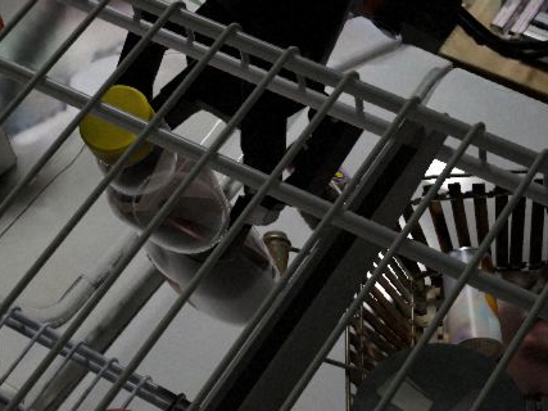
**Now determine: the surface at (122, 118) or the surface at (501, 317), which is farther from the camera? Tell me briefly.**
The surface at (501, 317) is the farther one.

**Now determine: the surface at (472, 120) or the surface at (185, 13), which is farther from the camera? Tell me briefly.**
The surface at (472, 120) is the farther one.

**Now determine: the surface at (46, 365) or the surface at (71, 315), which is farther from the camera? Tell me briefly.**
The surface at (71, 315) is the farther one.

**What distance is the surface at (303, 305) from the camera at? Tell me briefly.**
It's about 51.5 centimeters away.

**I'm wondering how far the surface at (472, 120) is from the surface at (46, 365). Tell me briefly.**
Around 99.6 centimeters.

